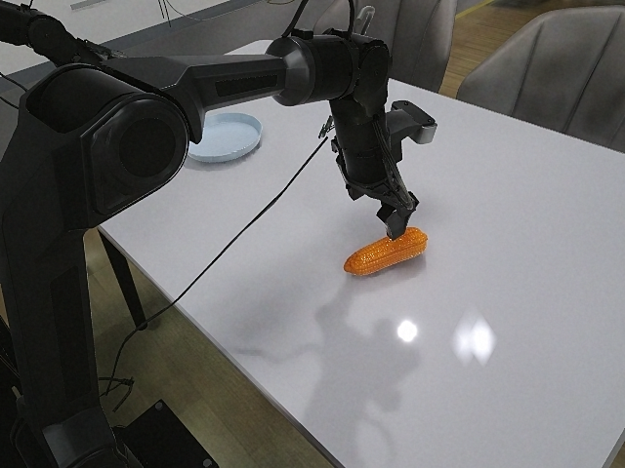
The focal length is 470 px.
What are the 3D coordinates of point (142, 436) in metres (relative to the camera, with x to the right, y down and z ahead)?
(-0.206, 0.246, 0.570)

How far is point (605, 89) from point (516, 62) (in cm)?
19.7

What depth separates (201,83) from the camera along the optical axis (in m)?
0.320

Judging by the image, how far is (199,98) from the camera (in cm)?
32.1

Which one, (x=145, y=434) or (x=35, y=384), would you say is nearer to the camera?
(x=35, y=384)

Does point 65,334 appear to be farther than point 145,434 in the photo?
No

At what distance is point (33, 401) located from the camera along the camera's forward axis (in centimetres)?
34.0

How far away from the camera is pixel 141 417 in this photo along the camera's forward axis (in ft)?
1.929

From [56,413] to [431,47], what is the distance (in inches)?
49.49

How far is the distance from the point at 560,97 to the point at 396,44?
21.70 inches

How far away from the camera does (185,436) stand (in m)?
0.565

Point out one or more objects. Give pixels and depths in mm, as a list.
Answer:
- orange corn (405, 248): 678 mm

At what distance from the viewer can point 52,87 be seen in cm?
30.1

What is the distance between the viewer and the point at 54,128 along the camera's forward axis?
298 millimetres

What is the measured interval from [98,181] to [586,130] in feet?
3.537

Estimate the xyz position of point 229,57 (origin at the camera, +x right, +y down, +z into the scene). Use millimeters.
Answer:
(-64, -135, 359)

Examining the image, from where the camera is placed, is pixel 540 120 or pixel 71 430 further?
pixel 540 120

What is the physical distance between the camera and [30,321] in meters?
0.307
